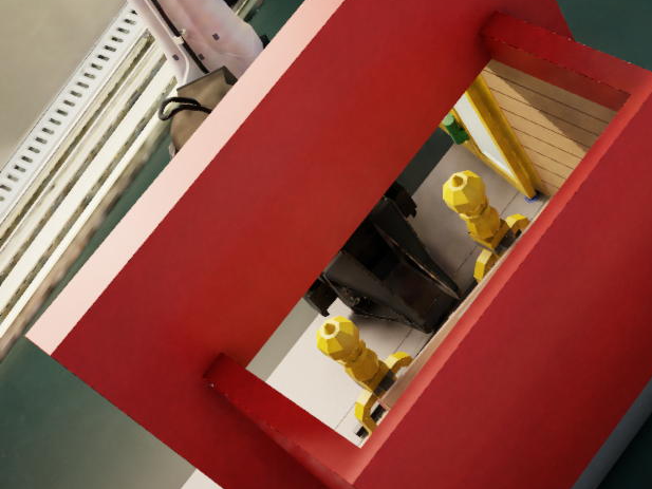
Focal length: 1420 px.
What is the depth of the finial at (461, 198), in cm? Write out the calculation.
Physical size ≈ 2.7 cm
Opposite edges: (451, 209), (480, 179)
Apparent size = sqrt((480 - 451)^2 + (209 - 179)^2) = 42 px
Distance from the camera = focal length * physical size / apparent size = 1420 * 2.7 / 42 = 91.3 cm
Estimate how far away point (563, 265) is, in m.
0.79
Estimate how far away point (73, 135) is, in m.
1.31
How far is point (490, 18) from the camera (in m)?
0.85
